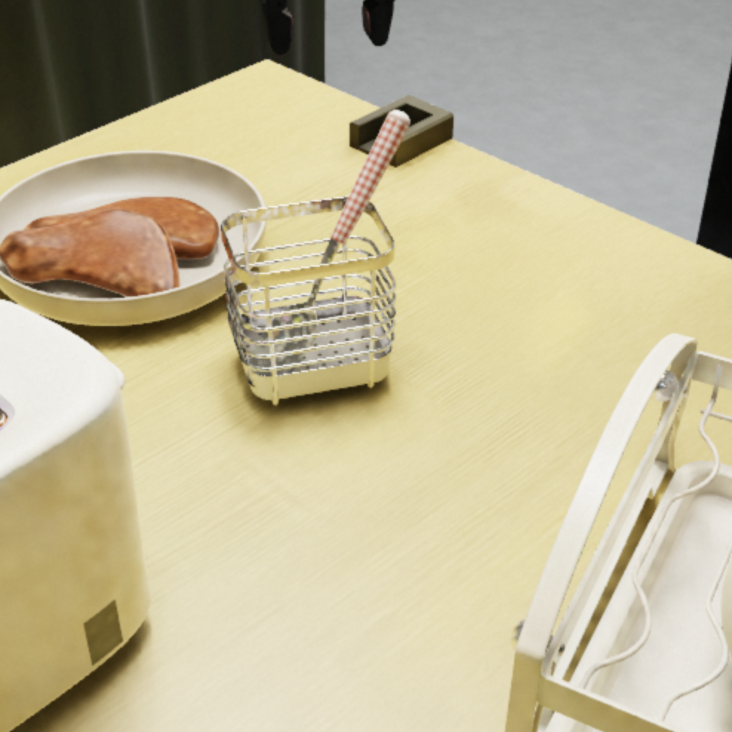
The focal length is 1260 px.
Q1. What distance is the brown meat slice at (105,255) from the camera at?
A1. 892 mm

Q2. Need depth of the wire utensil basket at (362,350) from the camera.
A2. 832 mm

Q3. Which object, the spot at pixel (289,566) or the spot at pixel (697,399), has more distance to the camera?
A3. the spot at pixel (697,399)

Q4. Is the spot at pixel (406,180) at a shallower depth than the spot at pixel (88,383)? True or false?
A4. false

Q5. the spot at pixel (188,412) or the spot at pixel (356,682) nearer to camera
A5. the spot at pixel (356,682)

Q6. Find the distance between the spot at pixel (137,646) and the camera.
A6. 653 mm

